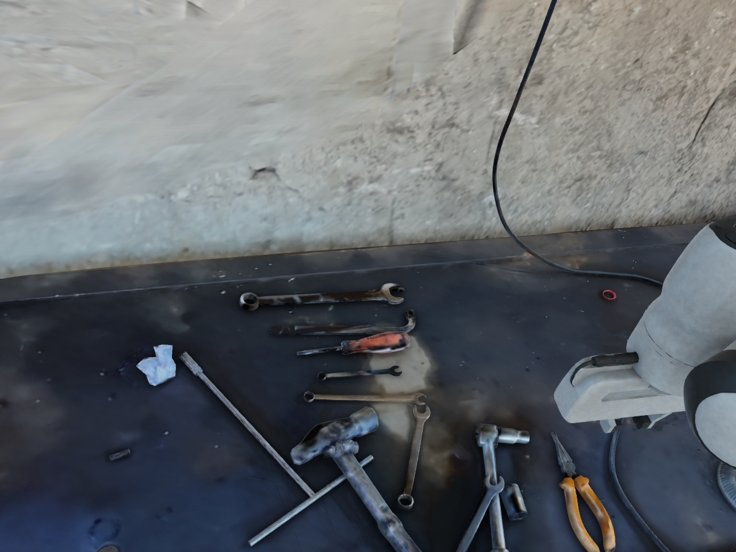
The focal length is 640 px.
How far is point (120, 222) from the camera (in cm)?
107.6
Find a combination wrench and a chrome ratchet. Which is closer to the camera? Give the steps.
Combination wrench: pixel (329, 297), depth ≈ 105.0 cm
Chrome ratchet: pixel (488, 438), depth ≈ 87.7 cm
Comparison: 87.7 < 105.0
Answer: chrome ratchet
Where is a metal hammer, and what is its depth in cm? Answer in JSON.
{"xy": [323, 441], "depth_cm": 82.8}
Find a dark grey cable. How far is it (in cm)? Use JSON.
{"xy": [513, 109], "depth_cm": 94.2}
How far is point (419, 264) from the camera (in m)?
1.13
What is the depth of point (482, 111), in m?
1.06
